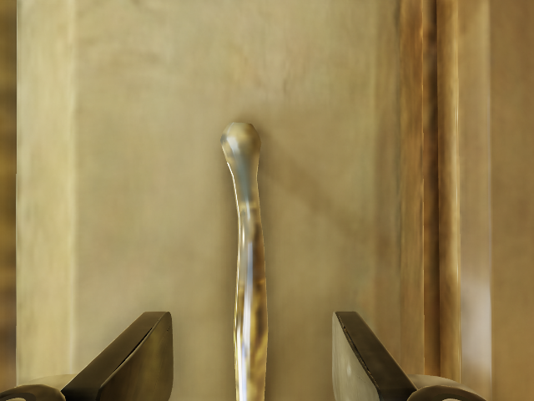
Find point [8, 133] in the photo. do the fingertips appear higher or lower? Lower
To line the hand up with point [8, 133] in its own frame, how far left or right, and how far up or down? Left: 8.6 cm / up: 6.3 cm
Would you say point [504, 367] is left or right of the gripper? Right
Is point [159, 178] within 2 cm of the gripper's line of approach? No
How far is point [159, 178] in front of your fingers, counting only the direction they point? 1.9 cm
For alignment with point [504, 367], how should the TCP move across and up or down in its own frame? Right: 10.5 cm / down: 3.1 cm
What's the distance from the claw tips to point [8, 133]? 10.9 cm
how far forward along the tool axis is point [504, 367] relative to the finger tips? 5.0 cm
